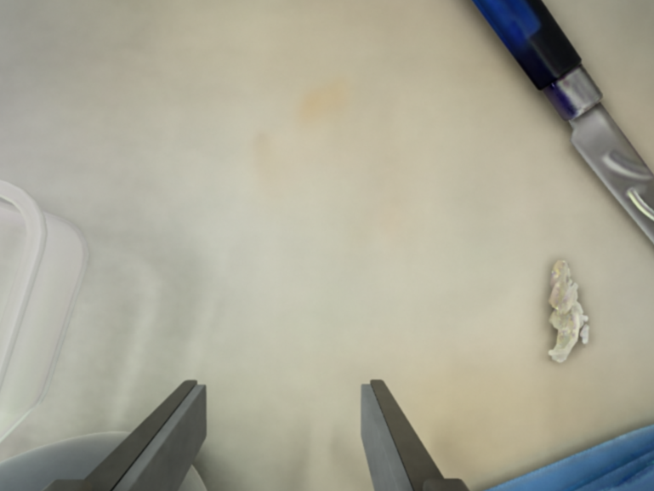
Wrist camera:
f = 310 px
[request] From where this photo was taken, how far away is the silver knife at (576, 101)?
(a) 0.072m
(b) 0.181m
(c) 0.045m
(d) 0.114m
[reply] (b)
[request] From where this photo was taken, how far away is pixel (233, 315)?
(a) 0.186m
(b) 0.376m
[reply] (a)
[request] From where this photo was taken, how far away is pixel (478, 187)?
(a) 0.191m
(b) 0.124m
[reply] (a)
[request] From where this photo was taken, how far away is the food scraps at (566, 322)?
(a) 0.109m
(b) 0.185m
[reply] (b)
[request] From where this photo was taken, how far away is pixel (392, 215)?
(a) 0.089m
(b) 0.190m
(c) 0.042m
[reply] (b)
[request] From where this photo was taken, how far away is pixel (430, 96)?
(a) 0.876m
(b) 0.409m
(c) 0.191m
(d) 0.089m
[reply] (c)
